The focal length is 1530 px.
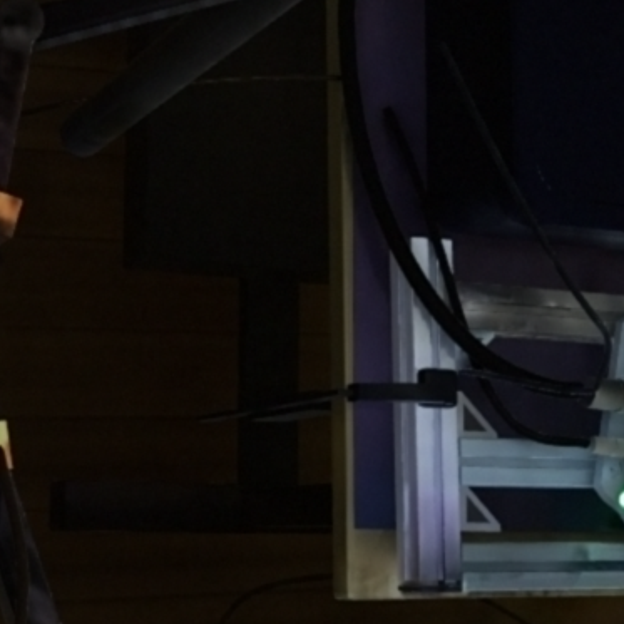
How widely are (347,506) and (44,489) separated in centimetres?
92.8

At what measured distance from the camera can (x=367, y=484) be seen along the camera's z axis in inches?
48.56

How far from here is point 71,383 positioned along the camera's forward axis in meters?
2.102

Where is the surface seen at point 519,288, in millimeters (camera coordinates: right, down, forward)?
(171, -19, 1278)

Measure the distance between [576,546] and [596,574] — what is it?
30 millimetres

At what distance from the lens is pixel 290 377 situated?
6.895 feet

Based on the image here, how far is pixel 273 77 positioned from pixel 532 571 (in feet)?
1.479

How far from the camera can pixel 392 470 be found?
124.5 centimetres

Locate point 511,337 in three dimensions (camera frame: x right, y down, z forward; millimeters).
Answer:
(168, 21, 1308)

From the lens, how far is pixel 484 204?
119.6cm

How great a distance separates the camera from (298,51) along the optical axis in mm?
2073

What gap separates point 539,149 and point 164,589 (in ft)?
3.799

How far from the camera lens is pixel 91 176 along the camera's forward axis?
2162 millimetres

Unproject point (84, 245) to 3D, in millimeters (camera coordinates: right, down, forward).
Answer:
(-320, -94, 2142)

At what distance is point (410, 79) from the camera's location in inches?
51.30

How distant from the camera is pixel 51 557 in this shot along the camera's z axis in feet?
6.734

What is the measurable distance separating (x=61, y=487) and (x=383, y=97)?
2.856ft
